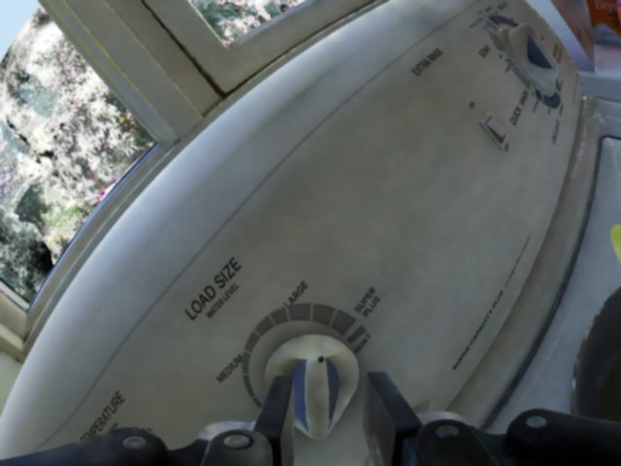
Q: hmm, the point at (x=586, y=282)... left of my hand or right?
A: Right
Q: Quick one: lateral offset from the jaws to the small washer knob seen at (x=337, y=389) (mm)?
A: Right by 5 mm
Q: Give me the in-plane correction for aiming the gripper at the point at (x=319, y=361). Report lengths in mm.
A: Left by 3 mm / up by 12 mm
Q: How close are the fingertips to the point at (x=599, y=227), distance-wise (mm)?
A: 234 mm
Q: Seen from my wrist camera, is the point at (x=586, y=282) above or below my line, and how far (mm)?
A: Up by 26 mm
